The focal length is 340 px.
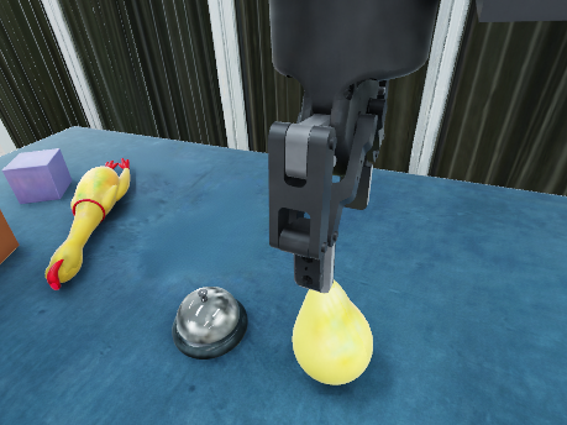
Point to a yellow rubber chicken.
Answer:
(98, 197)

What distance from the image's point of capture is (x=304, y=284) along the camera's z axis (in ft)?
0.627

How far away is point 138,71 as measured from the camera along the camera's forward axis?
967 millimetres

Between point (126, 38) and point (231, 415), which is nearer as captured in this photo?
point (231, 415)

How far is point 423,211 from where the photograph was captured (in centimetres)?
52.6

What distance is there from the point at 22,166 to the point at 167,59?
19.95 inches

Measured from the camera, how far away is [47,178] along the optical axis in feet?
1.871

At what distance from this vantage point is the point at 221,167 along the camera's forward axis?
0.676 metres

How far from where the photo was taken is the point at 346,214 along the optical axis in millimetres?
527

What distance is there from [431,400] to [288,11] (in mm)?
316

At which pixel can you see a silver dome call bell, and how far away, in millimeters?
(219, 332), 330 millimeters

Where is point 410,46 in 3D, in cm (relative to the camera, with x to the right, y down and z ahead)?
(5.1, -6.8, 14.0)

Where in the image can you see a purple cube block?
(32, 184)

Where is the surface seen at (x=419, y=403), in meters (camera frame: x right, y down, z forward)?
(0.115, 0.163, 0.295)

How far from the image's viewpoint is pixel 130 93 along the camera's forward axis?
3.366 ft

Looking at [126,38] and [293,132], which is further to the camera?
[126,38]

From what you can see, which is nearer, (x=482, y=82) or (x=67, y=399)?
(x=67, y=399)

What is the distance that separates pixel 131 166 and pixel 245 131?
336mm

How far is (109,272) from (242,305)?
19.5cm

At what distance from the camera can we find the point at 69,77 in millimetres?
1062
